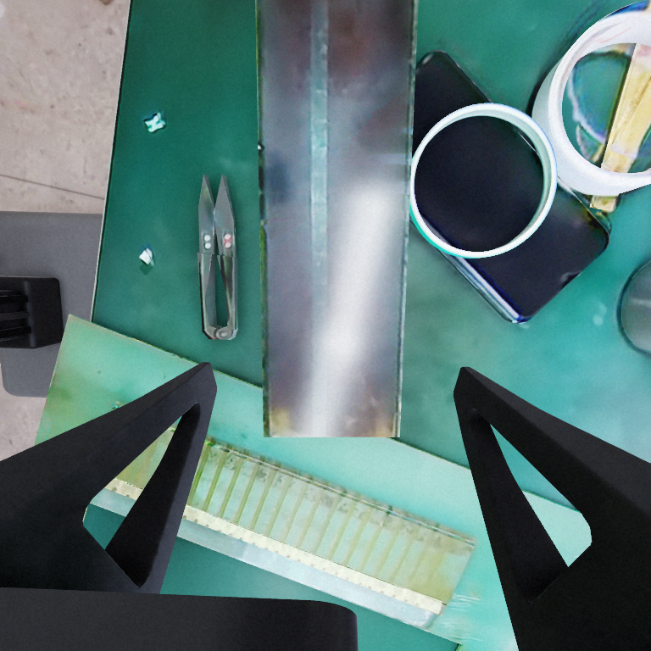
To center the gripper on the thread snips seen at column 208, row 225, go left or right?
Left
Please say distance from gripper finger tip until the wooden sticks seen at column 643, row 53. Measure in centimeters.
25.3 centimeters
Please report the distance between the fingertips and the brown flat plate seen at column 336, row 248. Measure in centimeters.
6.4 centimeters
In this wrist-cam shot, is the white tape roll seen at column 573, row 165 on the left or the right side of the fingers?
Right
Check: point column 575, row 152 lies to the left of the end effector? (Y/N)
N
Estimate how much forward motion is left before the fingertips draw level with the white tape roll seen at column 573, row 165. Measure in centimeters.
10.9 centimeters
